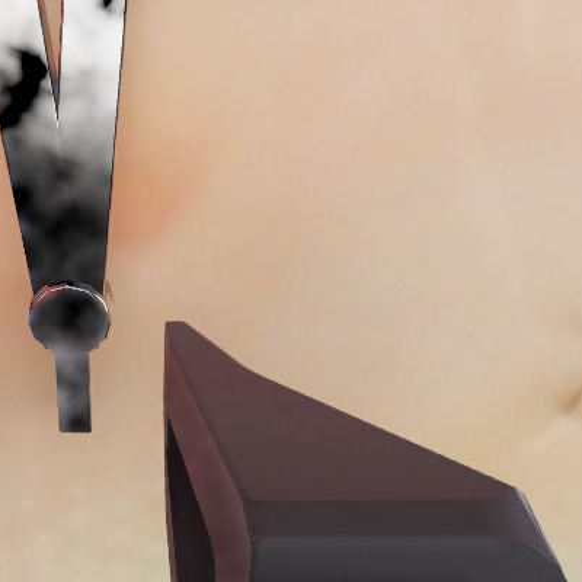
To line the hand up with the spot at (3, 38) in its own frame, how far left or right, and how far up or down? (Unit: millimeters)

left 7 millimeters; up 45 millimeters

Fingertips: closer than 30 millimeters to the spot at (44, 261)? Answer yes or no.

yes

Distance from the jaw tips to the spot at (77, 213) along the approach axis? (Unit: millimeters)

5 millimeters

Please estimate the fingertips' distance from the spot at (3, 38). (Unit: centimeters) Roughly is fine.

5 centimeters

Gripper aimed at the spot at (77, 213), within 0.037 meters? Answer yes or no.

yes

